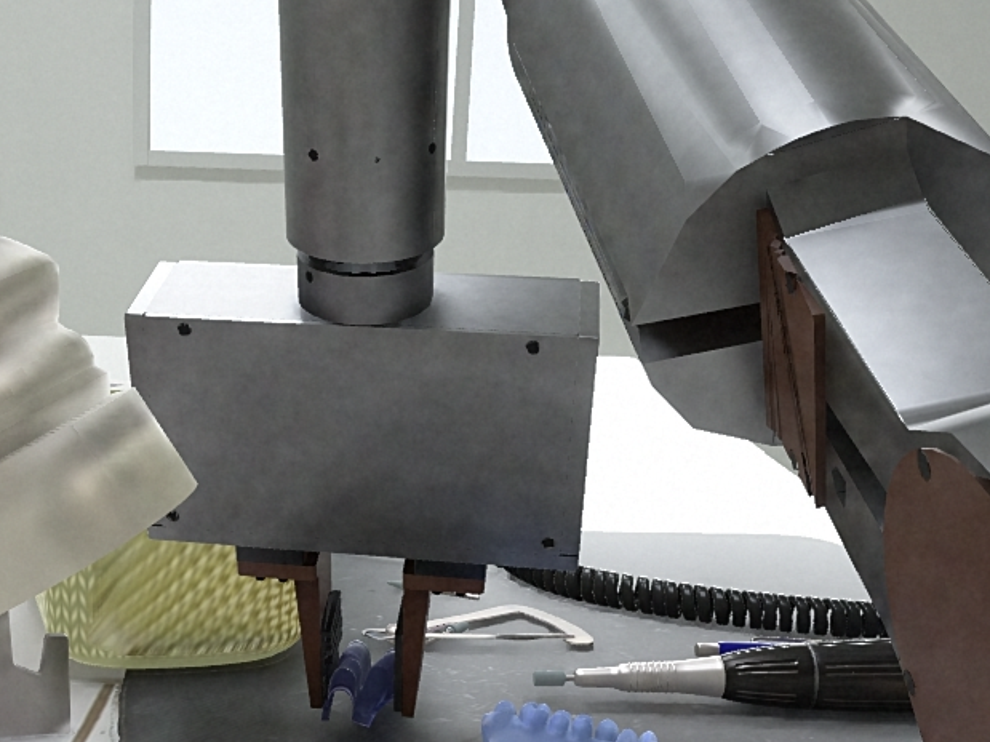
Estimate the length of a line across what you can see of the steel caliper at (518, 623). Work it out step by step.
Actual size ≈ 6.7 cm
Endpoints: (432, 620), (575, 625)
Size in the image = √((575 − 432)² + (625 − 620)²) = 143 px
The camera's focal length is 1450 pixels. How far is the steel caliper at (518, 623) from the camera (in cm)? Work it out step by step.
Distance = focal length × actual size ÷ size in the image = 1450 × 6.7 ÷ 143 = 67.9 cm
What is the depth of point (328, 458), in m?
0.46
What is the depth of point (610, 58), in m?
0.23
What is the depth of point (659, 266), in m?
0.21
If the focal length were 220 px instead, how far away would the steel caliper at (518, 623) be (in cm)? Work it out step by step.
Distance = focal length × actual size ÷ size in the image = 220 × 6.7 ÷ 143 = 10.3 cm
